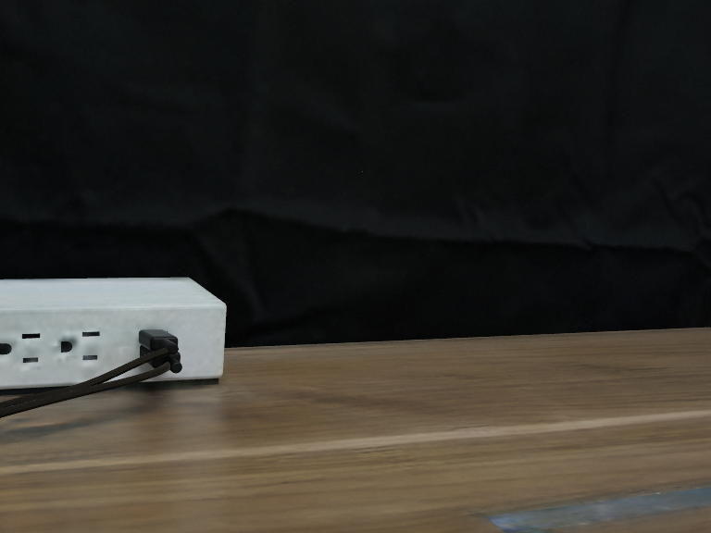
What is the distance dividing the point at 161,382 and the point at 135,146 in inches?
7.45

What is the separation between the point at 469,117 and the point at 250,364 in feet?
0.875

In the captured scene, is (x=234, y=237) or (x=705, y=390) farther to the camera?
(x=234, y=237)

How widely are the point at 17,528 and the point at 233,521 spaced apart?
0.269 feet

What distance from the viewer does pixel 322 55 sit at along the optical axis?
760 mm

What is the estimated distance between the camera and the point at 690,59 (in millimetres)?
867

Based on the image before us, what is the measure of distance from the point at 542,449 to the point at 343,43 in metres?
0.339

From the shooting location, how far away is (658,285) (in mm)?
881

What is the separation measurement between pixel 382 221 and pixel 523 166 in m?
0.119

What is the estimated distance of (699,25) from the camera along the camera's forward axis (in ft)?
2.846

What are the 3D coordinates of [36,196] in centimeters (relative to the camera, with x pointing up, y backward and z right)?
(4.4, -70.4, -20.1)

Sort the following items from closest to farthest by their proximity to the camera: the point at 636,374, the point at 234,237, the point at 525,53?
the point at 636,374 → the point at 234,237 → the point at 525,53

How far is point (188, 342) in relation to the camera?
598 millimetres

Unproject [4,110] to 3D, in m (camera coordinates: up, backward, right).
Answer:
(0.096, -0.690, -0.217)

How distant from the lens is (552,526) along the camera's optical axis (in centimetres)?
46.1

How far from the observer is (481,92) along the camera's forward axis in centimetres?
80.8

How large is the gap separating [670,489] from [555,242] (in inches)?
13.89

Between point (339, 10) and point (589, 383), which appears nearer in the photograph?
point (589, 383)

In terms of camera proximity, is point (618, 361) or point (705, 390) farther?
point (618, 361)

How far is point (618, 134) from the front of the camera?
2.837ft

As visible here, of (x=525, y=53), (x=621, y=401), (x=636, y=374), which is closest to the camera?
(x=621, y=401)

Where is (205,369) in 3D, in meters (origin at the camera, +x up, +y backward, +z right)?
(-0.056, -0.605, -0.081)

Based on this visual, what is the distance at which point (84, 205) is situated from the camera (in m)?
0.715
